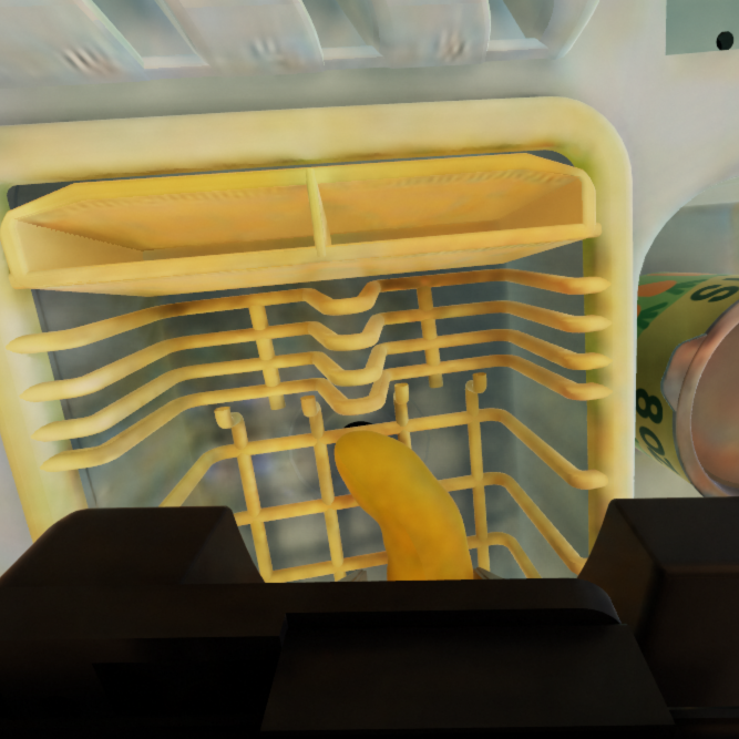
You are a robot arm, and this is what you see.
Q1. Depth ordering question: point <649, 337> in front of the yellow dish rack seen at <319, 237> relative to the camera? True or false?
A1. false

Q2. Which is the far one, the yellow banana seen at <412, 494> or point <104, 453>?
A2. the yellow banana seen at <412, 494>

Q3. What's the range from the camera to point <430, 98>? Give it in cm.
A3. around 8.7 cm

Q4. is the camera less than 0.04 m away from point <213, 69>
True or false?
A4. false

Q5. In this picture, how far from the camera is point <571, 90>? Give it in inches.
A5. around 3.4 in

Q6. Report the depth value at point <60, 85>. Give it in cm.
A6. around 8.6 cm

